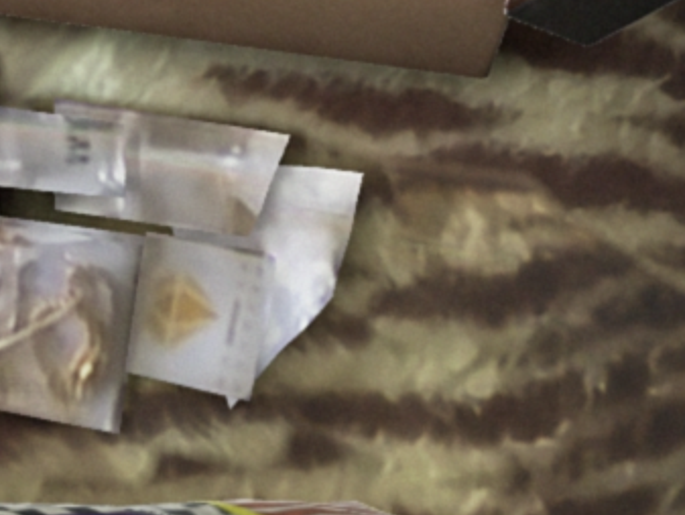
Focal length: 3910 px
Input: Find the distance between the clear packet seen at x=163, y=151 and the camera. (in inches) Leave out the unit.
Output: 40
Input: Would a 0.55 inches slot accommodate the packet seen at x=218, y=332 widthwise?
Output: Nope.
